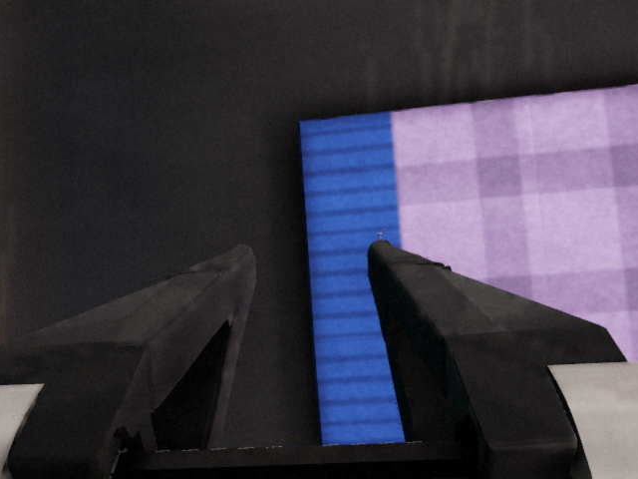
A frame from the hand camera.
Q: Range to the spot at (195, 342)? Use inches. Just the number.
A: 4.7
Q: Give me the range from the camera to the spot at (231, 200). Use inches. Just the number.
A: 9.1
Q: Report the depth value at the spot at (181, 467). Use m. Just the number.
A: 0.088
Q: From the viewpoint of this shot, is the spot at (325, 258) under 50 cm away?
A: yes
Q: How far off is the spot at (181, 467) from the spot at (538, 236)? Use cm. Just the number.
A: 15.1
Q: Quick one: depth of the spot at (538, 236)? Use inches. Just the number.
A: 8.0
